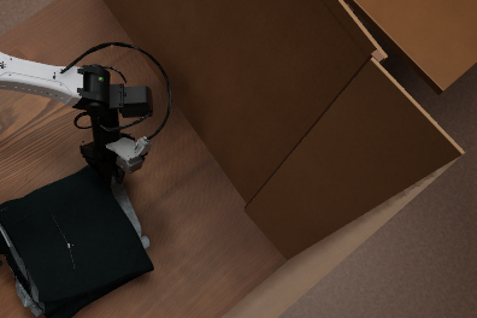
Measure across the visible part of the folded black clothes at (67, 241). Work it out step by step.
Physical size ≈ 25.7 cm
Edges: (15, 274), (122, 208)
Apparent size = √((122 − 15)² + (274 − 208)²) = 126 px
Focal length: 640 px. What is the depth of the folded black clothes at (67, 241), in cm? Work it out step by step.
Depth = focal length × physical size ÷ apparent size = 640 × 25.7 ÷ 126 = 130.5 cm
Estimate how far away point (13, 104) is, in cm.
147.6
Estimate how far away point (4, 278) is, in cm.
136.2
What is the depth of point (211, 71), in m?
1.210
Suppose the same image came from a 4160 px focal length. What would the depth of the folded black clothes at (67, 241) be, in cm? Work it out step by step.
Depth = focal length × physical size ÷ apparent size = 4160 × 25.7 ÷ 126 = 848.5 cm
